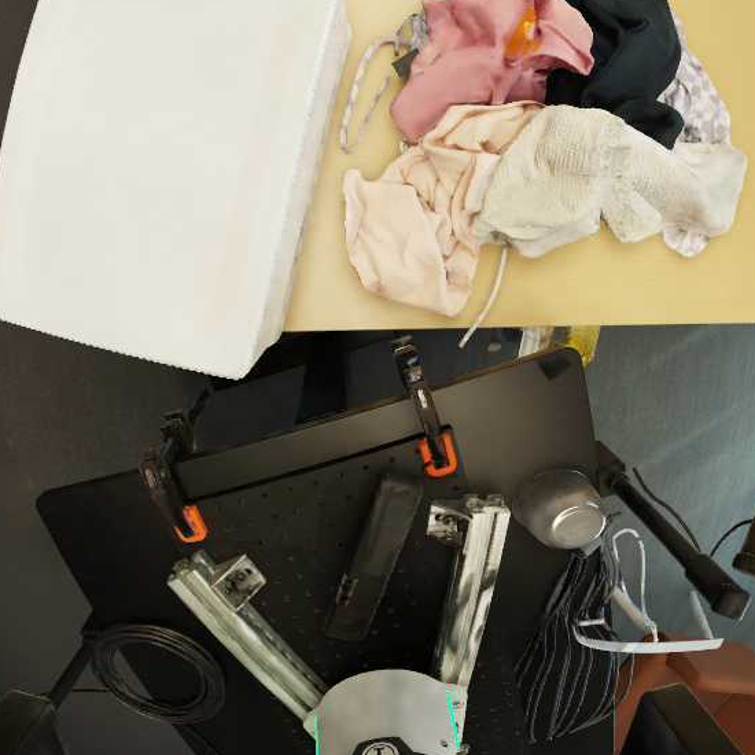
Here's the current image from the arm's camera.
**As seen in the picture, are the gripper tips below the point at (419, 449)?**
Yes.

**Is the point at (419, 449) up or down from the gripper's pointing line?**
To aim directly at the point at (419, 449), the end effector must shift, in its own frame, down.

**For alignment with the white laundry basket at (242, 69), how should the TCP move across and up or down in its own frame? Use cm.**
You'd go 7.9 cm left and 25.4 cm up.

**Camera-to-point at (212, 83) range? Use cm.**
I'd estimate 41.6 cm.

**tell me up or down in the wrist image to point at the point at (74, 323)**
Up in the wrist-cam view.

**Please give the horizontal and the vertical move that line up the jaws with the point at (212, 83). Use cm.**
10.4 cm left and 24.4 cm up, then it's aligned.

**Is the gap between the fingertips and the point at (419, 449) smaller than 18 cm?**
no

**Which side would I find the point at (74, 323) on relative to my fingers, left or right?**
Left, that's it.

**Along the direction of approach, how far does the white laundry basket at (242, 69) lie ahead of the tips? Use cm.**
Approximately 35.5 cm.

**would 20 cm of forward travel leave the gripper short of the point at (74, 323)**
yes

